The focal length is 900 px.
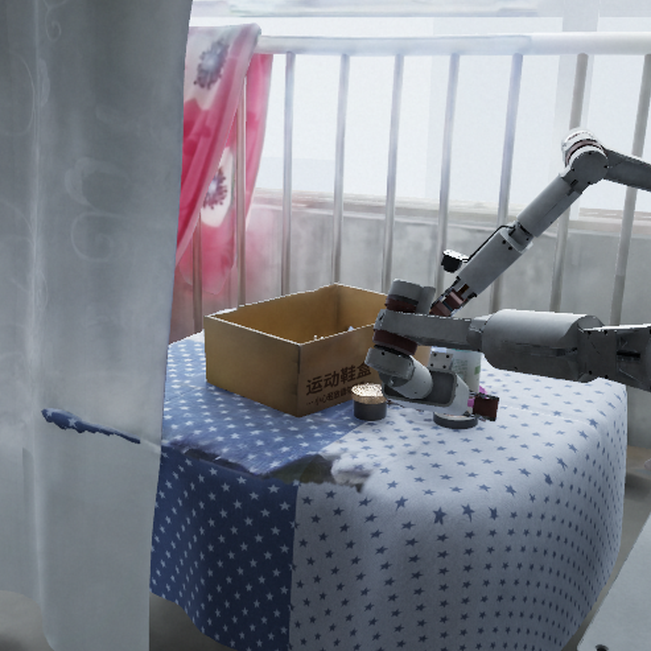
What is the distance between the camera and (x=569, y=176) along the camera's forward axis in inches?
45.49

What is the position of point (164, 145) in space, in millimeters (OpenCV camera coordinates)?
(-206, -229, 1157)

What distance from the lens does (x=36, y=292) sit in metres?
1.294

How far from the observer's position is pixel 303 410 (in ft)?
4.078

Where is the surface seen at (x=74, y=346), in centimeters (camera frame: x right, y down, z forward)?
(-35.0, 2.9, 124.7)

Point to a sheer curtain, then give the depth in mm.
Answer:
(4, 275), 1399 mm

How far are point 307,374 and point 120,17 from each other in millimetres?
519

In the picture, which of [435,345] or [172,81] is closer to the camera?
[435,345]

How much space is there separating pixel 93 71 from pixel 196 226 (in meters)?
1.321

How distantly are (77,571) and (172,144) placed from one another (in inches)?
24.61

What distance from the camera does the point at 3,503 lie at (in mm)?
1483

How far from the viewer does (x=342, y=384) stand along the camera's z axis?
4.241 feet

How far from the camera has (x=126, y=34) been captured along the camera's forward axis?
1154 millimetres

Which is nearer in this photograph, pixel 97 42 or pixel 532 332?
pixel 532 332

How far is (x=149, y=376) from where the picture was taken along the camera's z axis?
1.199 meters

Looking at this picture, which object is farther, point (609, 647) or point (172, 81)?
point (172, 81)

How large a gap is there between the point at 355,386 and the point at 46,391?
0.442 metres

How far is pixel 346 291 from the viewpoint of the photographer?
1.533 metres
